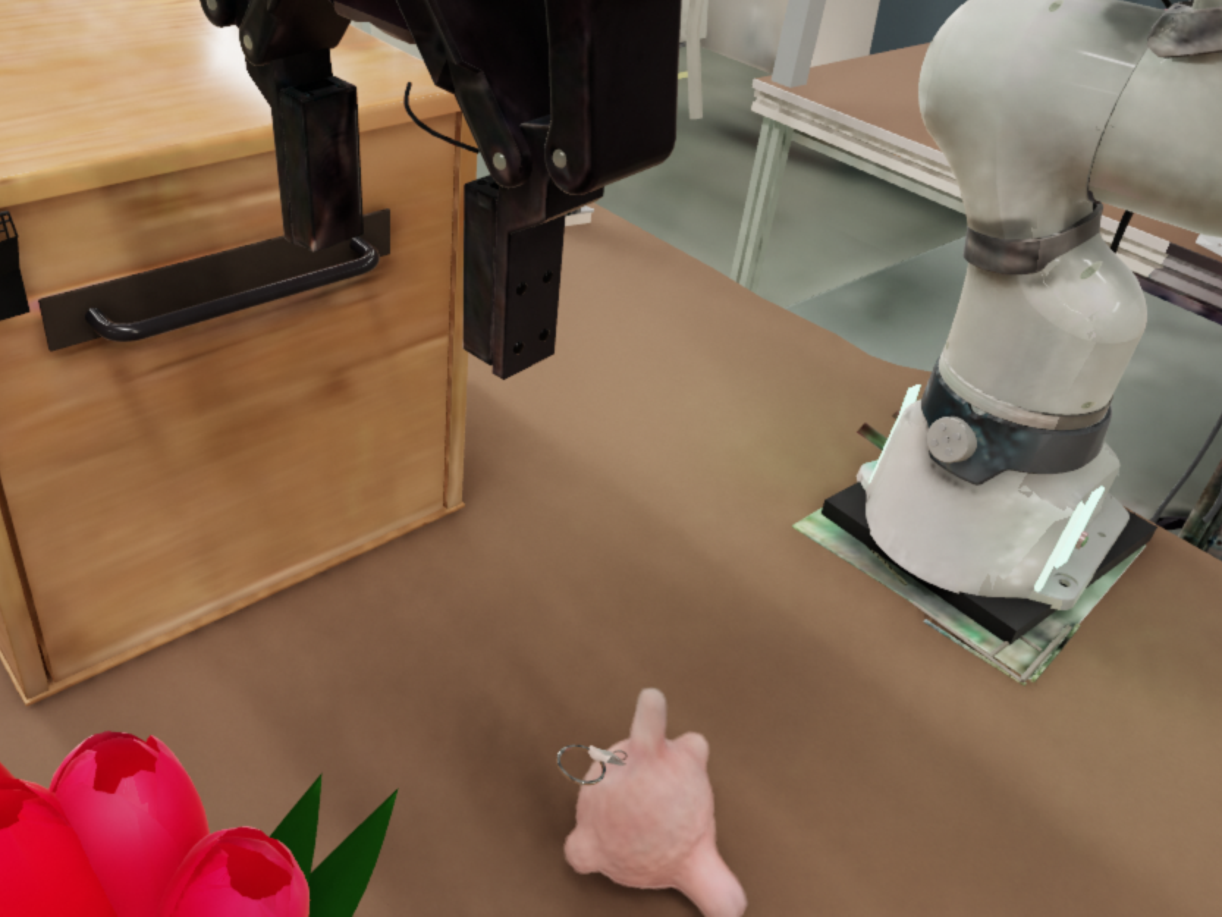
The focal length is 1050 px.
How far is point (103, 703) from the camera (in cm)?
65.8
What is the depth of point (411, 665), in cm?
69.8
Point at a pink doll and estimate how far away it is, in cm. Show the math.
Position in the image: (671, 832)
Edge pixels: (569, 832), (714, 797)
Size in the image = √((714 - 569)² + (832 - 797)²) = 149 px
Physical size ≈ 7.9 cm
Depth = focal length · physical size / size in the image = 1050 · 7.9 / 149 = 55.7 cm
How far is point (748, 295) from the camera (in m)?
1.147
